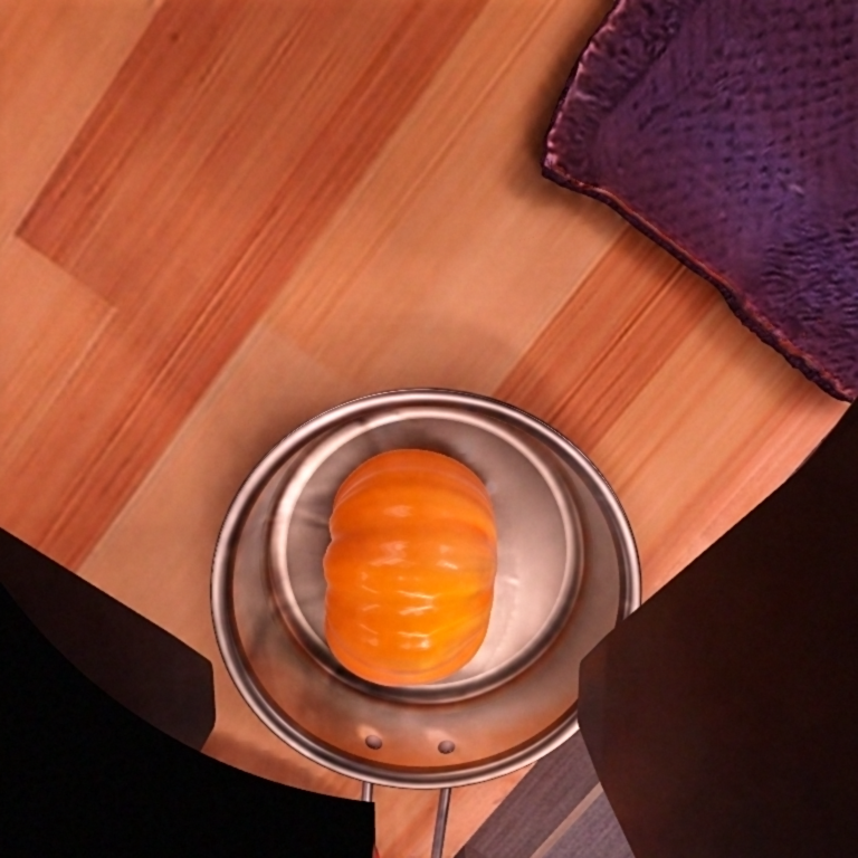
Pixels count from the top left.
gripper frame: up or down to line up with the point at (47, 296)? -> Up
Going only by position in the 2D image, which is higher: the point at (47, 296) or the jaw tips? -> The point at (47, 296)
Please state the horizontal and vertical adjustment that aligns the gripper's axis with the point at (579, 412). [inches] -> 1.8 in right and 1.6 in up
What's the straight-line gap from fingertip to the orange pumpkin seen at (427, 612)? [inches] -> 1.2 in
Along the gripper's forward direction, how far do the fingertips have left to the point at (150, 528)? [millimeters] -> 61 mm
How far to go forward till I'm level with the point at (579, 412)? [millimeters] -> 63 mm
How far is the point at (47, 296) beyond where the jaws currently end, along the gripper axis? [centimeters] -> 6.1 cm
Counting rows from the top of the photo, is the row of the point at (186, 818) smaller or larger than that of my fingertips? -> Larger
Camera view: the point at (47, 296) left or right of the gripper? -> Left
